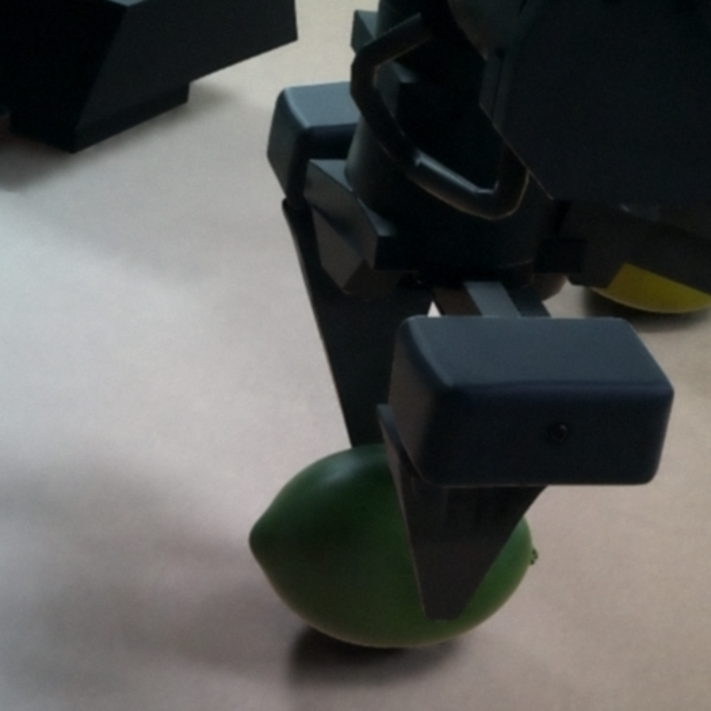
depth reading for the spot at pixel (x=180, y=0): 91 centimeters
farther from viewpoint the spot at pixel (x=513, y=573) vs the spot at pixel (x=328, y=33): The spot at pixel (x=328, y=33)
farther one between the spot at pixel (x=573, y=589) and the spot at pixel (x=341, y=57): The spot at pixel (x=341, y=57)
